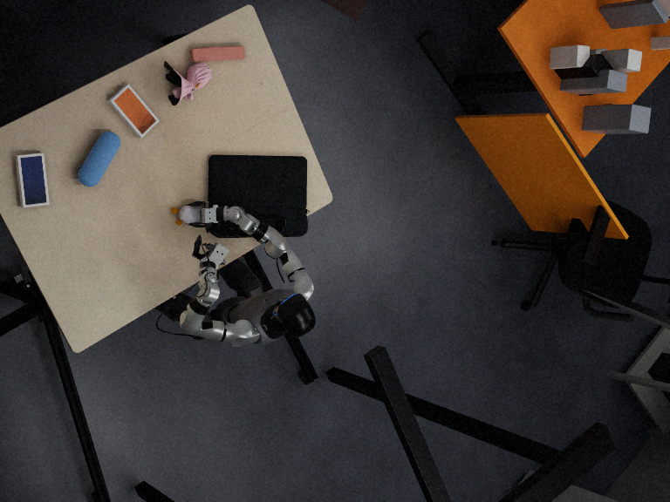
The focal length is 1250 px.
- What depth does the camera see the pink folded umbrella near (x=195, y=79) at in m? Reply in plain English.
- The camera is 4.31 m from the pink folded umbrella near (x=195, y=79).
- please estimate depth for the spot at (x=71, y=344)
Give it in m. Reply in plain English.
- Looks like 4.23 m.
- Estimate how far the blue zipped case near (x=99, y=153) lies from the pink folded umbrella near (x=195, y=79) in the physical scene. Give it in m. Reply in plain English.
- Estimated: 0.43 m.
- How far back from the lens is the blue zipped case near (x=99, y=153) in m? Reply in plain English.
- 4.16 m from the camera.
